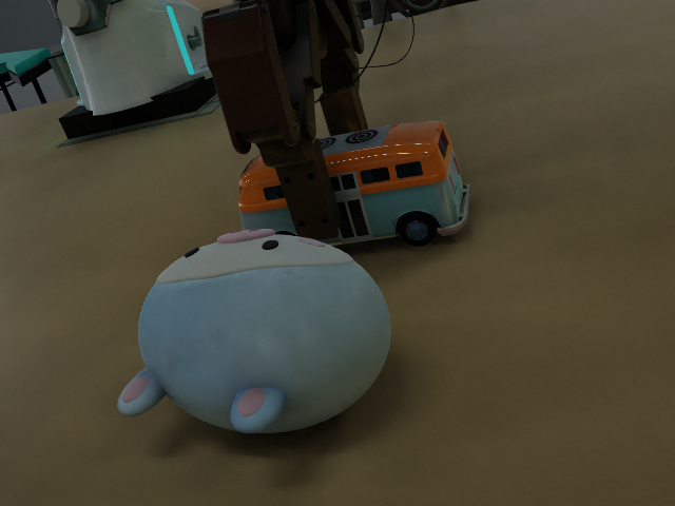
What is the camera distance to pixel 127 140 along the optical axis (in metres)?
0.74

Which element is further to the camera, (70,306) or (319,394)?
(70,306)

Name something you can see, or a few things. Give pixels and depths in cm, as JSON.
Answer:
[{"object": "light blue plush toy", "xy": [266, 293], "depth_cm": 23.7}]

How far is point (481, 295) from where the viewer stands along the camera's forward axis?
31.4 centimetres

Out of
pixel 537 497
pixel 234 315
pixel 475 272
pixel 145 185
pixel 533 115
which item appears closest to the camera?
pixel 537 497

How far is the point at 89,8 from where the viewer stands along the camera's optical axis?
73.6cm

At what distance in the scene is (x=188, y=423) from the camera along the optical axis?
0.958 ft

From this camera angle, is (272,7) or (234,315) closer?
(234,315)

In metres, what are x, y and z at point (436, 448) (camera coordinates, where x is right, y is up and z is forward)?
(0.033, -0.066, 0.242)

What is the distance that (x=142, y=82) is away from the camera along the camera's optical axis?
76.8 cm

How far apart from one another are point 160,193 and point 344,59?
0.756 feet

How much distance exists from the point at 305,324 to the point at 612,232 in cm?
17.2

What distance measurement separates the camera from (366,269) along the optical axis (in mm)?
363

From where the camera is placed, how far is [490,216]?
376mm

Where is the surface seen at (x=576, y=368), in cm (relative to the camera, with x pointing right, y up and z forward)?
(8.6, -4.2, 25.7)

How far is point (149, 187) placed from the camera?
1.919 ft

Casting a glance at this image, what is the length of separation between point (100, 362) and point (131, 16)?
0.51m

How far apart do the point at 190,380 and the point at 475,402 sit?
0.333 feet
